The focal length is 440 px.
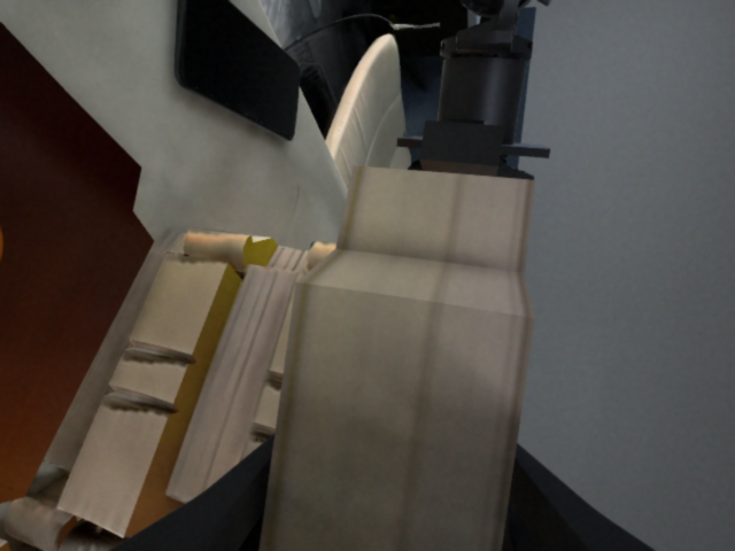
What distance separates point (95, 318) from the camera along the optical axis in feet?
0.72

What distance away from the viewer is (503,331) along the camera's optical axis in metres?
0.07

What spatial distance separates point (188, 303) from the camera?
0.822ft

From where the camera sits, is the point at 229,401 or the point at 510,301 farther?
the point at 229,401

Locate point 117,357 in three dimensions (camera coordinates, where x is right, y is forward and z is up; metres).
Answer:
(-0.147, 0.259, -0.048)

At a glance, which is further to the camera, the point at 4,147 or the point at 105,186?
the point at 105,186

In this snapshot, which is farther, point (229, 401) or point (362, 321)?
point (229, 401)

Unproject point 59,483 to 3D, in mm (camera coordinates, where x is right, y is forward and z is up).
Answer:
(-175, 250, -119)

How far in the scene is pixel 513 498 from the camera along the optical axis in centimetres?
9.1

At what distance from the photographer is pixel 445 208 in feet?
0.34

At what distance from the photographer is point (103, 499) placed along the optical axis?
0.702 feet

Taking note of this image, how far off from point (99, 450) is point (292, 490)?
0.634ft

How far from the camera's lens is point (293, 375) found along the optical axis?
0.08 meters

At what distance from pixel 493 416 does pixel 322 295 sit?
3.7cm

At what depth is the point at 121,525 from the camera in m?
0.21

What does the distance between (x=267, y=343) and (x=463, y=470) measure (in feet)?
0.62

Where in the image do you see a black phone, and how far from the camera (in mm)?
(255, 66), 379 mm

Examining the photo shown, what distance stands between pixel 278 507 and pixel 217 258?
0.22m
